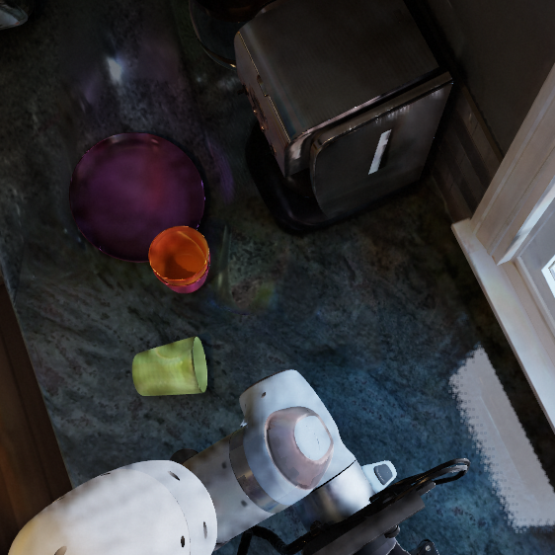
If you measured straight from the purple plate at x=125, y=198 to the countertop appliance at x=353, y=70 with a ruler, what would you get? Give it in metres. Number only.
0.48
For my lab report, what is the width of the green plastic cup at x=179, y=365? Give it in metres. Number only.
0.07
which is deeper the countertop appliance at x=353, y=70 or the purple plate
purple plate
